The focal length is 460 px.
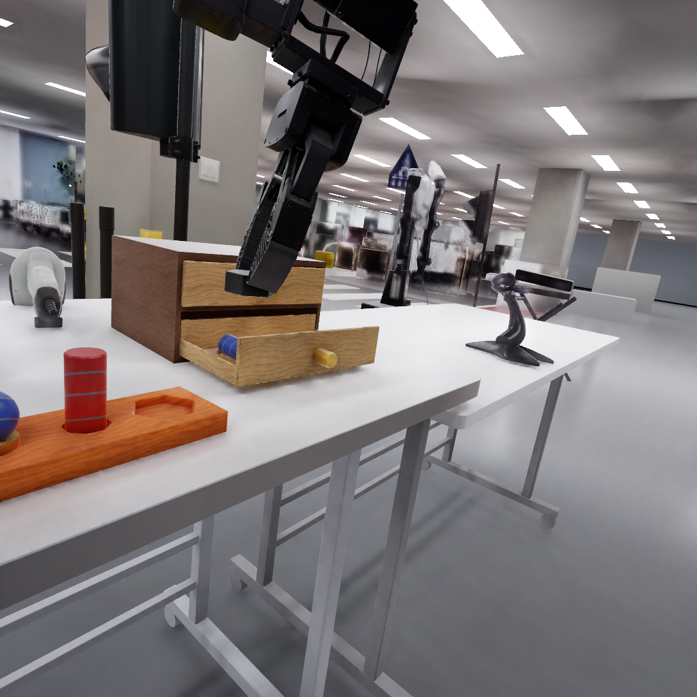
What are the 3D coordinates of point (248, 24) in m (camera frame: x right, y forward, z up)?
(-0.076, 0.349, 0.248)

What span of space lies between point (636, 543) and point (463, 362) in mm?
1296

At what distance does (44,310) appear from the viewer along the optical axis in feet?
1.845

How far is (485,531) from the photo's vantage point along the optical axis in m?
1.577

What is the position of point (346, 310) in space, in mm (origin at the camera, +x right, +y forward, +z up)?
(-5, 1290, 107)

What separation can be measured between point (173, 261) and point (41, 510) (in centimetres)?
30.0

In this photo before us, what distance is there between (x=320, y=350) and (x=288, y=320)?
0.434 ft

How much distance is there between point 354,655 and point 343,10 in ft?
3.514

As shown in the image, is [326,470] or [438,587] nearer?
[438,587]

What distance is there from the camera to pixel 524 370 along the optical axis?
0.877 metres

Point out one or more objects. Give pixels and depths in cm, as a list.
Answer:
- barcode scanner [44,273]: 59.9 cm
- black stand [501,282]: 102.9 cm
- orange wooden block [182,414]: 35.4 cm
- chest [279,343]: 45.6 cm
- red cylinder [84,410]: 28.8 cm

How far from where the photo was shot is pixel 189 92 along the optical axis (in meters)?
1.633

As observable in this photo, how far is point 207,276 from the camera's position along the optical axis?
1.636ft

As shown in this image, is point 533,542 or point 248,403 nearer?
point 248,403

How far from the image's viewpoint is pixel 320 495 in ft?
5.413

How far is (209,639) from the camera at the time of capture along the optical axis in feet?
3.068

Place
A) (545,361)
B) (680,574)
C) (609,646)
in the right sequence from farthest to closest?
(680,574) > (609,646) > (545,361)

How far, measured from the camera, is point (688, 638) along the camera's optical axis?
122.5 cm
